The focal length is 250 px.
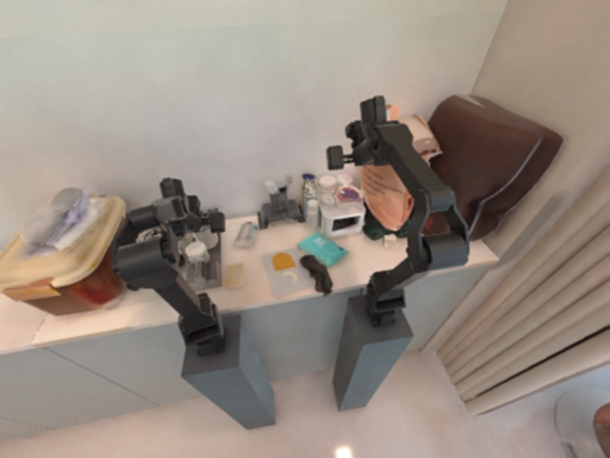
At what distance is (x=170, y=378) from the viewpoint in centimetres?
103.0

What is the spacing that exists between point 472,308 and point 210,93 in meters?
1.308

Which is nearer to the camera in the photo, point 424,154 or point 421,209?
point 421,209

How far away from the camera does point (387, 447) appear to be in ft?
3.838

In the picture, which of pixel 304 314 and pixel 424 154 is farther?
pixel 304 314

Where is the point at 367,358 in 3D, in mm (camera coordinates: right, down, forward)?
(184, 380, 735)

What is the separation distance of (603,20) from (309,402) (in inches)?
65.15

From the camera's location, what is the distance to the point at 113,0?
21.52 inches

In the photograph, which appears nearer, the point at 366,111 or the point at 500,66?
the point at 366,111

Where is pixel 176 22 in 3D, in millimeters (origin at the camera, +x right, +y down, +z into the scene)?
(-302, -488, 590)

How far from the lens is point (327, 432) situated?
121.5cm

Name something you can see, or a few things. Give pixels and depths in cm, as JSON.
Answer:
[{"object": "long grey tray", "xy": [210, 270], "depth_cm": 77.8}, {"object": "dark grey organizer", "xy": [291, 212], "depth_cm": 94.8}]

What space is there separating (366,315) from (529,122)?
25.96 inches

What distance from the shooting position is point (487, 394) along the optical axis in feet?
3.593

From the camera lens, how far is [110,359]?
82.3 cm

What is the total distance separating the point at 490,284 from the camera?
966mm

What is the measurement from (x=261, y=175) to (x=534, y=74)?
0.828 meters

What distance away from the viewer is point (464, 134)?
26.80 inches
